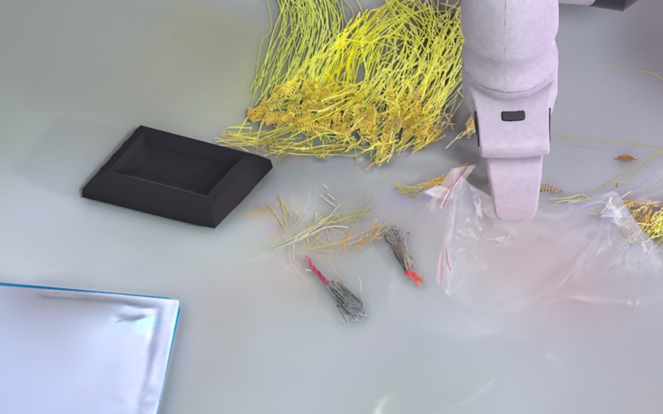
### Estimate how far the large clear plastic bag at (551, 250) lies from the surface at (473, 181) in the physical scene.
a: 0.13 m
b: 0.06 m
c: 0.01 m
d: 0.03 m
a

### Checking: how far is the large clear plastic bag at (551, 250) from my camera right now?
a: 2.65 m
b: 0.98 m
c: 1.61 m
a

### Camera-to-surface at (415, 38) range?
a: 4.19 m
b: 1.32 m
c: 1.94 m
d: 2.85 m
d

